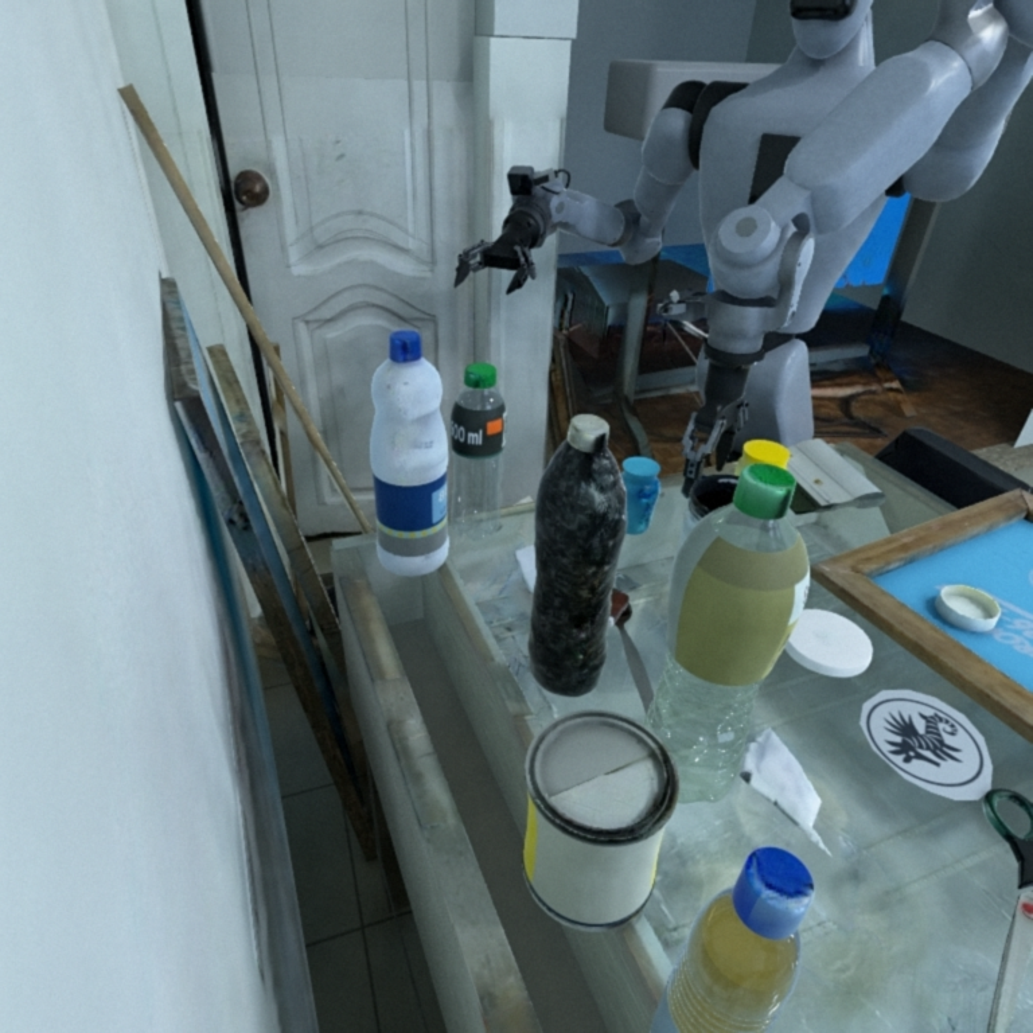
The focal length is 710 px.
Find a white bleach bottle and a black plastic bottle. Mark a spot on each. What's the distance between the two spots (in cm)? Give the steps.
White bleach bottle: pixel (416, 405), depth ≈ 67.8 cm
Black plastic bottle: pixel (595, 495), depth ≈ 53.0 cm
Difference in the image plane ≈ 17.9 cm
Depth difference = 67.8 - 53.0 = 14.8 cm
Distance = sqrt(difference in the image plane^2 + depth difference^2) = sqrt(17.9^2 + 14.8^2) = 23.2 cm
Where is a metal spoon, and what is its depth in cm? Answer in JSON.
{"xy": [642, 683], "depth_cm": 66.4}
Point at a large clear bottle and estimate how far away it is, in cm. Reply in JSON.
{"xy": [710, 687], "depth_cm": 48.8}
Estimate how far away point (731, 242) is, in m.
0.75
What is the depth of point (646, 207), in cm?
140.5
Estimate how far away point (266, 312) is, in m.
1.62
